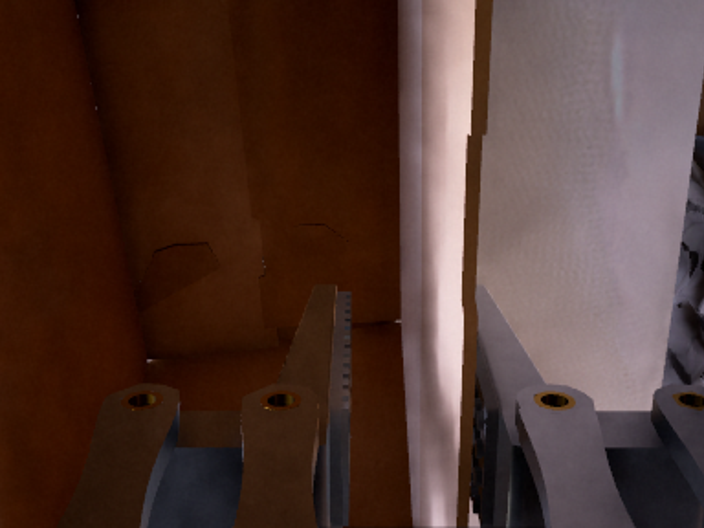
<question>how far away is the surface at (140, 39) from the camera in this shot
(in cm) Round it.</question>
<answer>29 cm.</answer>
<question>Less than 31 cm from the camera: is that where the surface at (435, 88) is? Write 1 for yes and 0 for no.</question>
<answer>1</answer>
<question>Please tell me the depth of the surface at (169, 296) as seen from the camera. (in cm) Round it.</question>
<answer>34 cm.</answer>
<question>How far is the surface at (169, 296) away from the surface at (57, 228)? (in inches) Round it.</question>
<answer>3 in.</answer>
